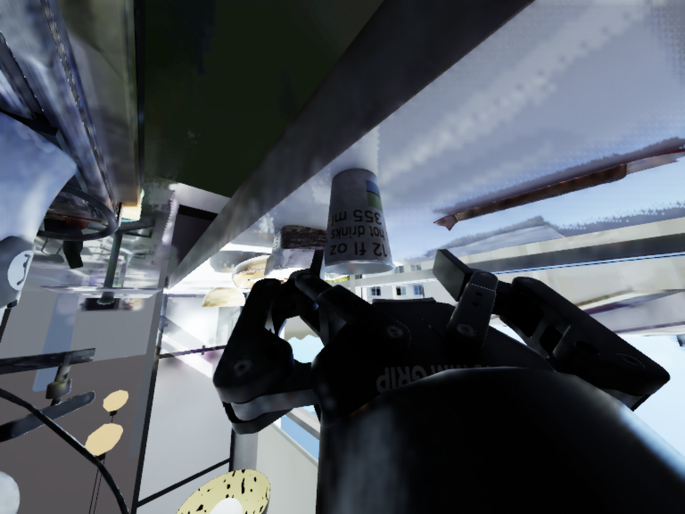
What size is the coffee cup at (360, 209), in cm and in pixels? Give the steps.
Physical size: about 13.4 cm
Edge pixels: (360, 168), (360, 274)
Size in the image = 274 - 168 = 106 px
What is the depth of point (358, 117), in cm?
20.0
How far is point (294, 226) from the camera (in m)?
0.396
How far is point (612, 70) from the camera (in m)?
0.143
